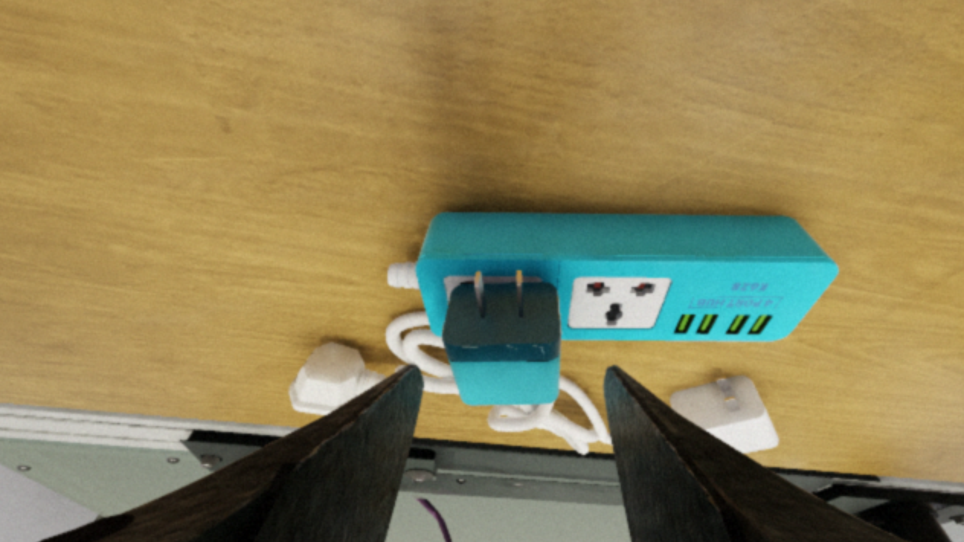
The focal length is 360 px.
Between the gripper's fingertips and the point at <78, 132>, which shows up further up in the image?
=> The point at <78, 132>.
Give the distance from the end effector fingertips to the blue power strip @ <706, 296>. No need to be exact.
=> 8 cm.
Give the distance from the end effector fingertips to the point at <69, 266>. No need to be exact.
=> 22 cm.
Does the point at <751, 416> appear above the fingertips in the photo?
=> No.
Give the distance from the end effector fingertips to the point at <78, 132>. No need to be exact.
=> 17 cm.
